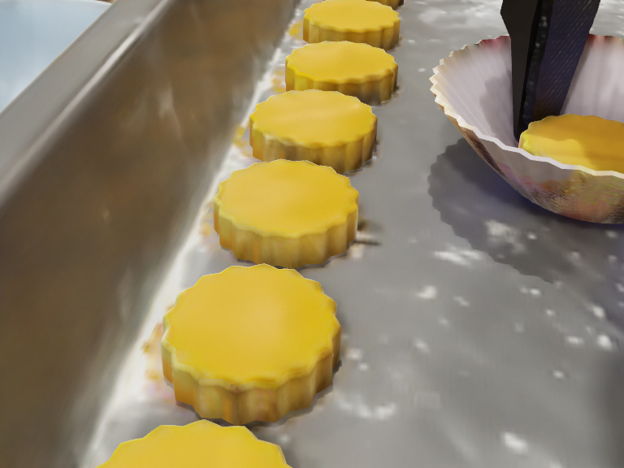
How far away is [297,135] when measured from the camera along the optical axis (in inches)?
8.94

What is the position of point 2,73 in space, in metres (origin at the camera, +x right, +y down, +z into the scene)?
(-0.091, -0.047, 0.247)

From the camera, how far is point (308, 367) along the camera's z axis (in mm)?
152

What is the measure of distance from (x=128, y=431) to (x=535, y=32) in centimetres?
14.2

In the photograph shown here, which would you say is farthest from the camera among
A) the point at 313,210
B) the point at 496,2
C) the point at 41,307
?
the point at 496,2

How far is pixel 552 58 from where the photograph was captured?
220mm

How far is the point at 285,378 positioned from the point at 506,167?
0.267 ft

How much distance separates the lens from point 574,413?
15.7 cm

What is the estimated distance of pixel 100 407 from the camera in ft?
0.50

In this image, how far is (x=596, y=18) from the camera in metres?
0.34

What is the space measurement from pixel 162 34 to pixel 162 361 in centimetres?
8.5

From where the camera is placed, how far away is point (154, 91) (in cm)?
19.5

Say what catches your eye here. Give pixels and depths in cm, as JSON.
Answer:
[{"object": "yellow flower cookie", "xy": [293, 220], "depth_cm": 19.3}, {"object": "cupcake liner", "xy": [574, 191], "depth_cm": 19.0}]

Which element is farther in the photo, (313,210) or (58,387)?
(313,210)

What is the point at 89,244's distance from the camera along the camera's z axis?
0.516 feet

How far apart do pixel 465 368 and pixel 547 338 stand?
0.82 inches

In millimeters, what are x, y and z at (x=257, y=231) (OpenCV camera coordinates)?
(-12, -1, 189)

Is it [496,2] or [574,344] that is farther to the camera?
[496,2]
